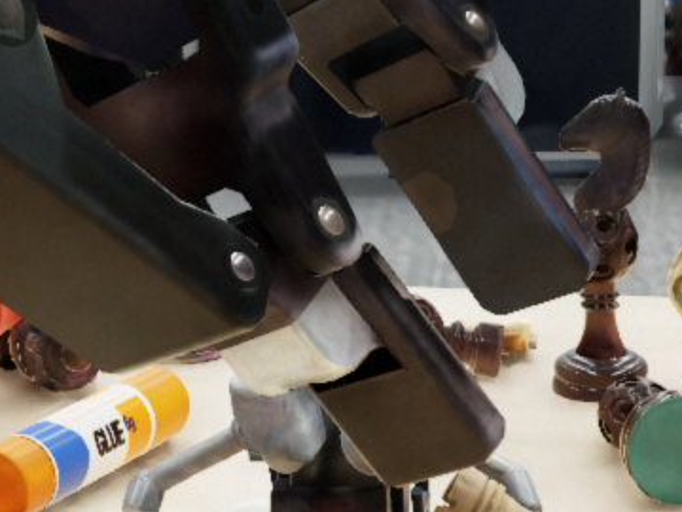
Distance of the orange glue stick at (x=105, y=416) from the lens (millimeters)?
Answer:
485 millimetres
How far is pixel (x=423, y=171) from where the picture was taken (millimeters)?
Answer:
295 millimetres
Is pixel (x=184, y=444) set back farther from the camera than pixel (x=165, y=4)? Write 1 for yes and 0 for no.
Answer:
1
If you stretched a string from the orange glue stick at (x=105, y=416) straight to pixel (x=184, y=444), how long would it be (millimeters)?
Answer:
42 millimetres
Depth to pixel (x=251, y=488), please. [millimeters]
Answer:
483 millimetres
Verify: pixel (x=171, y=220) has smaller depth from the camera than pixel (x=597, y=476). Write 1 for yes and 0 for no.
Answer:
1
